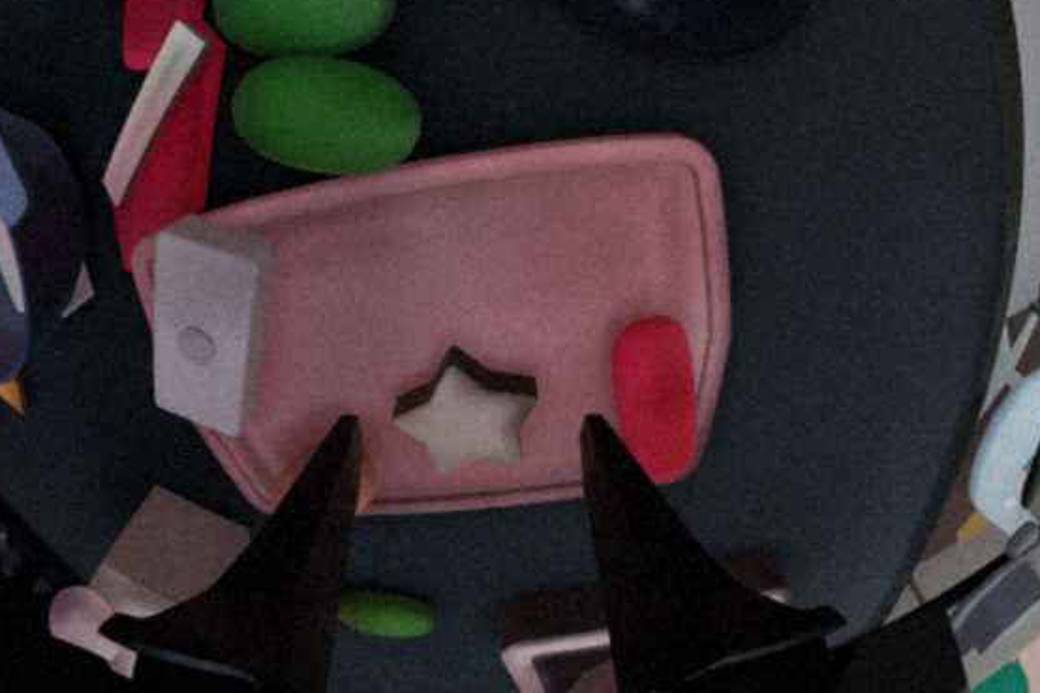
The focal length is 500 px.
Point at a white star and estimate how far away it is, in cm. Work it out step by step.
Location: (483, 431)
Edge pixels: (405, 393), (521, 438)
Size in the image = √((521 - 405)² + (438 - 393)²) = 124 px
Actual size ≈ 4.7 cm
Distance from the camera = focal length · actual size / size in the image = 500 · 4.7 / 124 = 19.0 cm
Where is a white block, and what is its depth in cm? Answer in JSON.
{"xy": [207, 286], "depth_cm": 15.0}
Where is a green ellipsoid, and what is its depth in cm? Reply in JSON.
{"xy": [363, 126], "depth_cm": 12.8}
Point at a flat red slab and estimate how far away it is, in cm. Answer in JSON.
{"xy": [160, 173], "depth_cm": 15.6}
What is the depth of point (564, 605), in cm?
26.6
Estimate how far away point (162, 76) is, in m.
0.13
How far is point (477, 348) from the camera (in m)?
0.18
